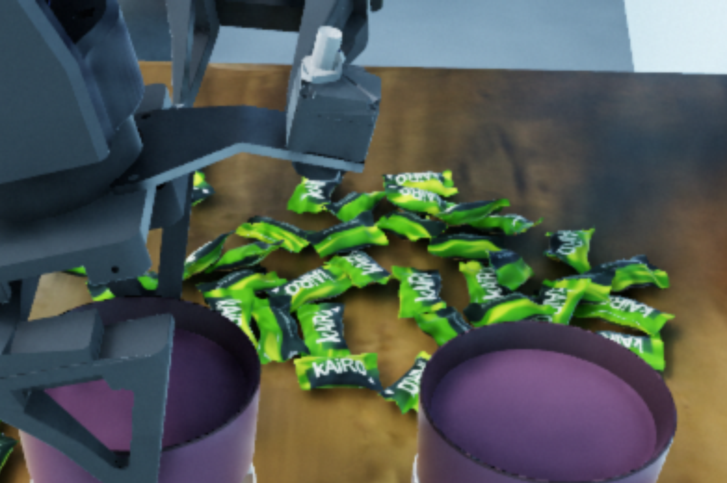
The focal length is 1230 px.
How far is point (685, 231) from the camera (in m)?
0.721
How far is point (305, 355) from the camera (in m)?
0.638
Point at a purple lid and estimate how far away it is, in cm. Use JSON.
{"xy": [584, 409], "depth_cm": 47.1}
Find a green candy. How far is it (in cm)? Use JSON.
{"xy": [311, 372], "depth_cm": 62.1}
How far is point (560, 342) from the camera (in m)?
0.495
